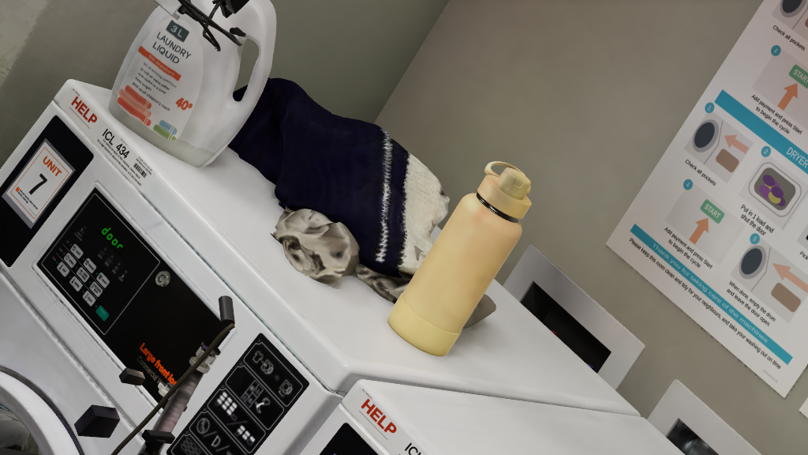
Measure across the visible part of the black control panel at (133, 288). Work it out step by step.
True size ~ 13.5 cm
Edge pixels: (92, 327), (164, 260)
Size in pixels = sqrt((164 - 92)**2 + (327 - 260)**2) = 98 px
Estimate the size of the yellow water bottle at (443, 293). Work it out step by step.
True size ~ 20.9 cm
Edge pixels: (411, 344), (497, 209)
Size in pixels = sqrt((497 - 411)**2 + (344 - 209)**2) = 160 px
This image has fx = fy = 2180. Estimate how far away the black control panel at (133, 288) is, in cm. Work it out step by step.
Distance from the camera = focal length * true size / size in pixels = 2180 * 13.5 / 98 = 300.3 cm
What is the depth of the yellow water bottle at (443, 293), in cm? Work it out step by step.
Distance from the camera = focal length * true size / size in pixels = 2180 * 20.9 / 160 = 284.8 cm
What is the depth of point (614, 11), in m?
3.414
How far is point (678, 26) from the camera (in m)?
3.335
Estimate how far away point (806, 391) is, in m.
3.112
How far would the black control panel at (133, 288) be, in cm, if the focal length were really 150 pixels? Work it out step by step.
Distance from the camera = focal length * true size / size in pixels = 150 * 13.5 / 98 = 20.7 cm
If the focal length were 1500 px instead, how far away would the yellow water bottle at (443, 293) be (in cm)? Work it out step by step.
Distance from the camera = focal length * true size / size in pixels = 1500 * 20.9 / 160 = 195.9 cm
